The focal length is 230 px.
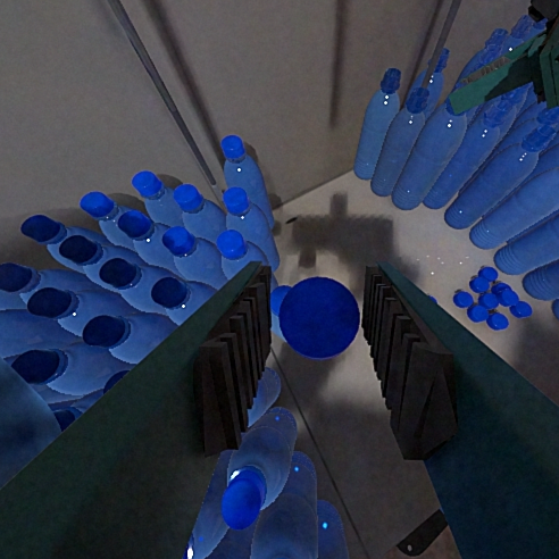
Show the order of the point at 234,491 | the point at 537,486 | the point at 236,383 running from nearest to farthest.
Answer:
the point at 537,486 < the point at 236,383 < the point at 234,491

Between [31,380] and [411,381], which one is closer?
[411,381]

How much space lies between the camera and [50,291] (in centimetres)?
25.9

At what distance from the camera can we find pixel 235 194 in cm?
26.8

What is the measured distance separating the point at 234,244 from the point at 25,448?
18.0 cm

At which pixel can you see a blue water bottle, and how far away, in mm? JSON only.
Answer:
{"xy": [430, 151], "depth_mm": 277}

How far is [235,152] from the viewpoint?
0.299m

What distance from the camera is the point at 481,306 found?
34.6 cm

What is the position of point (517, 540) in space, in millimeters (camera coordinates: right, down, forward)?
(24, 25, 20)

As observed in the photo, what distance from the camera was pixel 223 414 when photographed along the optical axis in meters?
0.042

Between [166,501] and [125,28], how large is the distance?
11.49 inches

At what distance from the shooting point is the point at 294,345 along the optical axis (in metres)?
0.075

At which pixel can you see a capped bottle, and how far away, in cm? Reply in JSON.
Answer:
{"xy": [283, 532], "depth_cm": 19.4}

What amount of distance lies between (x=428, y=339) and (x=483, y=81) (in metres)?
0.334

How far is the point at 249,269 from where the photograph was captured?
0.068 meters

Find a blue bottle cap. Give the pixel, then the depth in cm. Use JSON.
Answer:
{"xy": [314, 334], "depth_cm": 7.4}

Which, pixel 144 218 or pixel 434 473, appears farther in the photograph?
pixel 144 218

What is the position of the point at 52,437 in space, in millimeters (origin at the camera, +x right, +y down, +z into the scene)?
(-141, 100, 181)

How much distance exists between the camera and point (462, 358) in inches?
1.13
